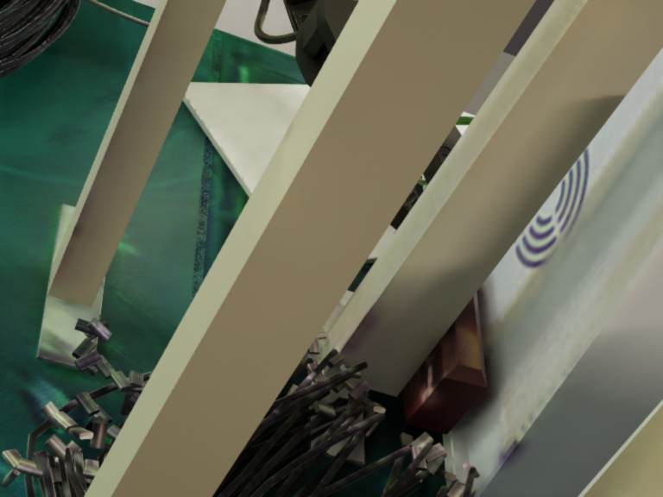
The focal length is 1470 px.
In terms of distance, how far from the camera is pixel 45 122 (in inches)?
39.86

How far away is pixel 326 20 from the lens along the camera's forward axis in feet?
3.391

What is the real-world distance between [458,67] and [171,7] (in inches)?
15.92

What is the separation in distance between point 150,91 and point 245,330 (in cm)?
37.2

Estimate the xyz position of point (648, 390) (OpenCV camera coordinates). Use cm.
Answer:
(18.6, 8.3, 86.1)

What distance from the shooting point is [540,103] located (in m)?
0.802

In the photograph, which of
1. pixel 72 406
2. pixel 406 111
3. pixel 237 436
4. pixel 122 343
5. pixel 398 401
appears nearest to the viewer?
pixel 406 111

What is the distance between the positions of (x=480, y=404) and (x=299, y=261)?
53.6 centimetres

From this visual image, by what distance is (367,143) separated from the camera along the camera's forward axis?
1.289 feet

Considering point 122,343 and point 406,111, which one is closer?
point 406,111

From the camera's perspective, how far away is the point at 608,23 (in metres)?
0.768

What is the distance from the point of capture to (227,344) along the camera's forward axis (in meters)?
0.447

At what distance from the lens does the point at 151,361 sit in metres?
0.896

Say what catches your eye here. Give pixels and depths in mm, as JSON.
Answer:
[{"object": "dark red box", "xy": [439, 384], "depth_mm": 907}, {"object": "loose black cables", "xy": [63, 474], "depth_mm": 762}]

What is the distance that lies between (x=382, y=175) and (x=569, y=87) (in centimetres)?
41.6

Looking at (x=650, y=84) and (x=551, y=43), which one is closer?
(x=551, y=43)

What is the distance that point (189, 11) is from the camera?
2.484ft

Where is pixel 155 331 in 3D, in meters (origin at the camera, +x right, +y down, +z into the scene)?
(-0.110, 0.052, 0.916)
